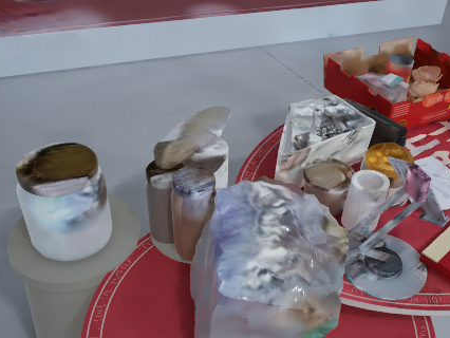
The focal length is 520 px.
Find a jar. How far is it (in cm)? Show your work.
Position in the image: (53, 223)
Endpoints: (52, 143), (75, 259)
Apparent size = sqrt((75 - 52)^2 + (259 - 143)^2) = 118 px
Actual size ≈ 21.6 cm
Depth = focal length * actual size / apparent size = 520 * 21.6 / 118 = 95.2 cm
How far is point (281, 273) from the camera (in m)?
0.78
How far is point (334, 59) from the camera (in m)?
1.39
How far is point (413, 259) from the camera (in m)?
0.92
